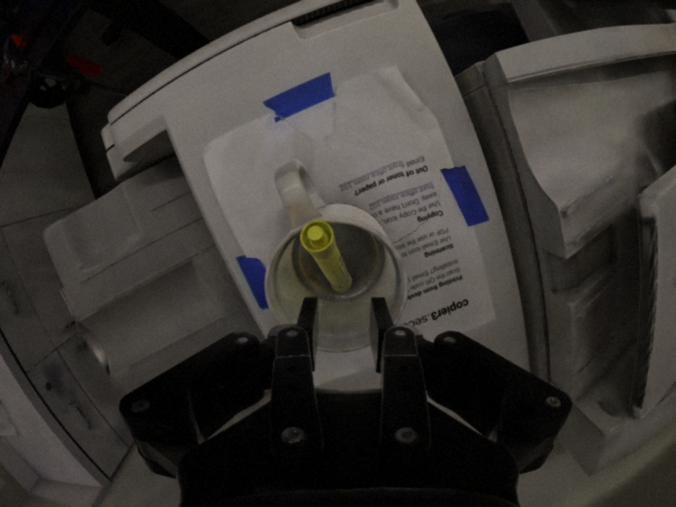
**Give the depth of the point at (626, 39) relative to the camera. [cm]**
18.7 cm

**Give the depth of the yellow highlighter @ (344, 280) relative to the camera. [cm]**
25.4 cm

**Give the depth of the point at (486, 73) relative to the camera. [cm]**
24.0 cm

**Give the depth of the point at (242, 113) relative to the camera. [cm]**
27.3 cm

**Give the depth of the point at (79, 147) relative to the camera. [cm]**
119.1 cm

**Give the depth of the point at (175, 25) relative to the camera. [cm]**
46.1 cm

